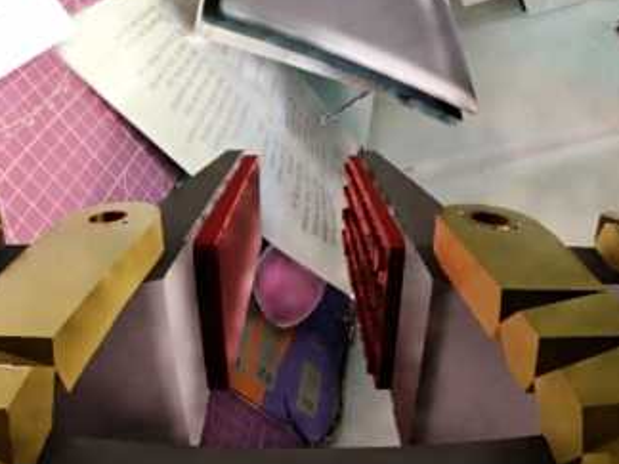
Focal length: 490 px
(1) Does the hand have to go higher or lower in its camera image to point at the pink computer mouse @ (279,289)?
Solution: down
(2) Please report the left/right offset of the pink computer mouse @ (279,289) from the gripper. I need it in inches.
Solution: left 0.7 in
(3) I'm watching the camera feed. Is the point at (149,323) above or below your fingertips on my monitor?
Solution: below
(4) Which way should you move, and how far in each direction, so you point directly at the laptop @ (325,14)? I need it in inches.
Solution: right 0.7 in, up 2.8 in
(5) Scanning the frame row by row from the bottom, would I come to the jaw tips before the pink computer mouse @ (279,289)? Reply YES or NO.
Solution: NO
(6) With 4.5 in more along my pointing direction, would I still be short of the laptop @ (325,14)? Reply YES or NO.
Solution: YES
